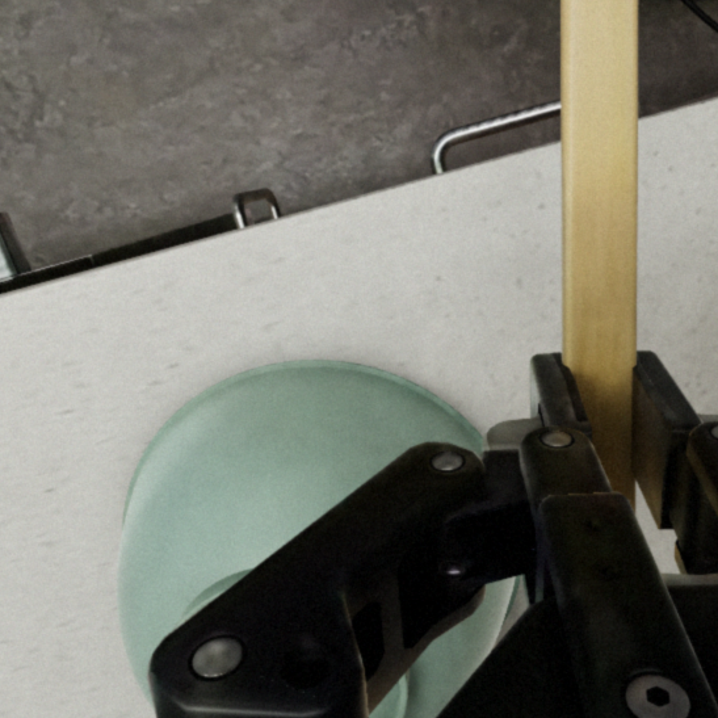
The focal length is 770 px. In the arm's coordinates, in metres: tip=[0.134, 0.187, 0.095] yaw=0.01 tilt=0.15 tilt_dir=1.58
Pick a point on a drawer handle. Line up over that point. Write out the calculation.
Drawer handle: at (515, 121)
Where the gripper would land: (528, 289)
Offset right in the picture ≈ 0.006 m
Offset up in the picture ≈ 0.065 m
Picture right, in the arm's axes = (cos(yaw), sin(yaw)) = (cos(0.01), sin(0.01)) = (1.000, 0.010)
Picture up, in the arm's axes = (-sin(yaw), cos(yaw)) = (-0.010, 1.000)
Move = offset right × picture right + offset up × picture up = 0.006 × (1.000, 0.010) + 0.065 × (-0.010, 1.000) = (0.005, 0.065) m
Goal = tip + move = (0.134, 0.187) + (0.005, 0.065) = (0.139, 0.252) m
Distance to move = √(0.005² + 0.065²) = 0.065 m
Lined up before moving (within 0.02 m)? 0.065 ≥ 0.02, so no
